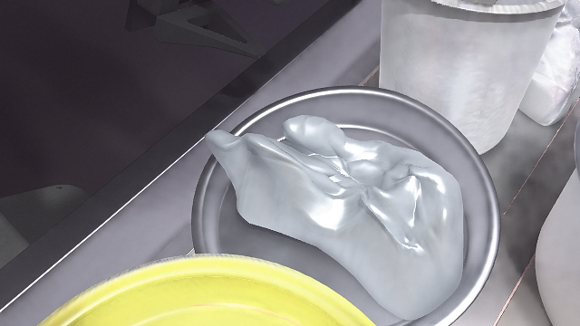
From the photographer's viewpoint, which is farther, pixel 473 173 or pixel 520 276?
pixel 520 276

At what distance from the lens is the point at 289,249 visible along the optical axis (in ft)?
1.23

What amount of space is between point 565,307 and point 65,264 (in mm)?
380

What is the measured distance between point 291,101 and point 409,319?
0.20m

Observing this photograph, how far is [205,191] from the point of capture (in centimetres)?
39.1

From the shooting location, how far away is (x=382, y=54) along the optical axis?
497 mm

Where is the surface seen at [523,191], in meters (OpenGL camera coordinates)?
(0.229, -0.028, -0.501)

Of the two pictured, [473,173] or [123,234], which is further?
[123,234]

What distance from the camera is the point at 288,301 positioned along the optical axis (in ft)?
0.99

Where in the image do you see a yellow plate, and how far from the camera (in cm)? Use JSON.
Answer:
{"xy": [245, 307], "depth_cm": 30.9}

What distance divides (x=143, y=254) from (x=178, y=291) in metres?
0.17

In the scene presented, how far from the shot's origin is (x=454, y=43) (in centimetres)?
40.8

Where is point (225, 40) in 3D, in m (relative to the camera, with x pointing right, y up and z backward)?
(-0.047, 0.090, -0.374)

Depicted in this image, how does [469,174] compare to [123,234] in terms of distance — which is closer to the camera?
[469,174]

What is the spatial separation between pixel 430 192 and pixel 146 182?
0.23 m

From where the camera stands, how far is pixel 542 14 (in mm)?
387

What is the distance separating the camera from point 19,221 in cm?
90.5

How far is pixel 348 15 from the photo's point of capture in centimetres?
55.6

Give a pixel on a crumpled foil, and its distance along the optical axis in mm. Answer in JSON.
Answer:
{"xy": [380, 206], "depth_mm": 321}
